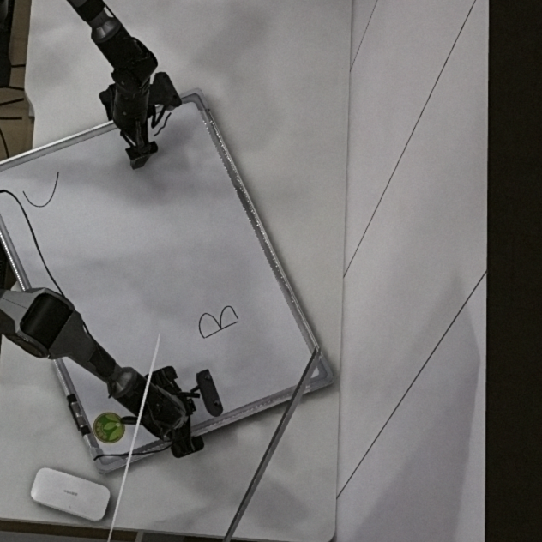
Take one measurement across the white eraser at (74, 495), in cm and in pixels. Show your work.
True size ≈ 13.0 cm
Opposite edges: (34, 482), (107, 506)
Size in pixels = √((107 - 34)² + (506 - 482)²) = 77 px
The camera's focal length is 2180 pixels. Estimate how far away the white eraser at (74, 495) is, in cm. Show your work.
Depth = focal length × true size / size in pixels = 2180 × 13.0 / 77 = 368.1 cm
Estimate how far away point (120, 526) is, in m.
3.700
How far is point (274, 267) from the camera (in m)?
3.846
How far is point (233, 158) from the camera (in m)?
3.938
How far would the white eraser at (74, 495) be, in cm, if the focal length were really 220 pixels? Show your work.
Depth = focal length × true size / size in pixels = 220 × 13.0 / 77 = 37.1 cm
